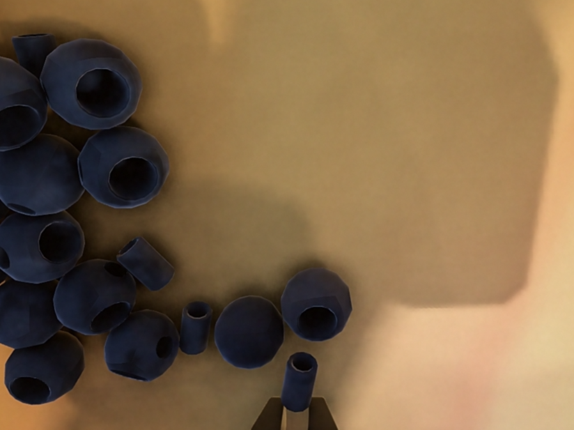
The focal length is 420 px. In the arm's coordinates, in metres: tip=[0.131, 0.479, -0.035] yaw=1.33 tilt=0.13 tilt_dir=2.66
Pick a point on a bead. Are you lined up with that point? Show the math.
Bead: pixel (89, 68)
Going straight down, the gripper lands at: (300, 365)
Error right in the image ~ -0.036 m
Error up in the image ~ 0.088 m
Image right, in the arm's axes = (cos(yaw), sin(yaw)) = (cos(1.33), sin(1.33)) = (0.238, 0.971)
Image up, in the arm's axes = (-sin(yaw), cos(yaw)) = (-0.971, 0.238)
Move = error right * image right + error up * image up = -0.036 * (0.238, 0.971) + 0.088 * (-0.971, 0.238) = (-0.094, -0.014) m
Target = tip + move = (0.131, 0.479) + (-0.094, -0.014) = (0.037, 0.465) m
Distance to move = sqrt((-0.094)**2 + (-0.014)**2) = 0.095 m
Lined up (within 0.02 m)? 0.095 >= 0.02, so no
